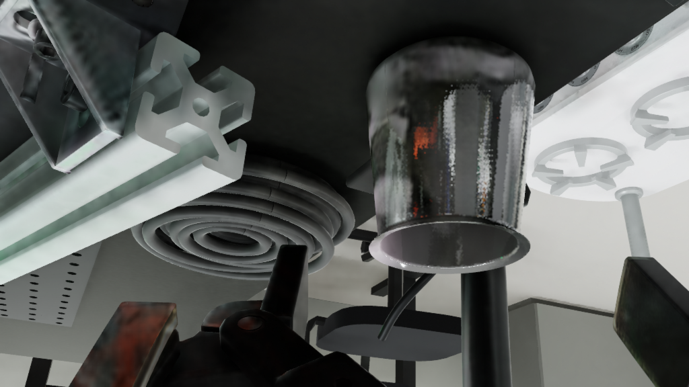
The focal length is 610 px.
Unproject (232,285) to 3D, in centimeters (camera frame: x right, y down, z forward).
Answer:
(-9.3, 7.6, 50.5)

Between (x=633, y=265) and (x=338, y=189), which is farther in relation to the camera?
(x=338, y=189)

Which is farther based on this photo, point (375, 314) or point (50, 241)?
point (375, 314)

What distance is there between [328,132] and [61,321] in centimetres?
47.0

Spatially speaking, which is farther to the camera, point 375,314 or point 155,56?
point 375,314

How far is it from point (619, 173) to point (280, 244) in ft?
2.383

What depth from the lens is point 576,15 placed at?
0.198 m

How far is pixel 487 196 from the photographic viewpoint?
0.621ft

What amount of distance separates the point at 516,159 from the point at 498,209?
20 mm

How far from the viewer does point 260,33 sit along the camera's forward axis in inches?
8.47

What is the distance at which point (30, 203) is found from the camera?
0.232 metres

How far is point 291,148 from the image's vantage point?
0.948 ft

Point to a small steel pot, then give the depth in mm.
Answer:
(439, 101), 197 mm

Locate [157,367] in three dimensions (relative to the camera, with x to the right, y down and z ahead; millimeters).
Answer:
(-32, 30, 103)

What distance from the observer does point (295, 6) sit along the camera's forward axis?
202 millimetres

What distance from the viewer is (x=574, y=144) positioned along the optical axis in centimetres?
83.9

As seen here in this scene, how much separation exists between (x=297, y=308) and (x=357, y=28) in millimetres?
114

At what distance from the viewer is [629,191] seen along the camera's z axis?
962 mm
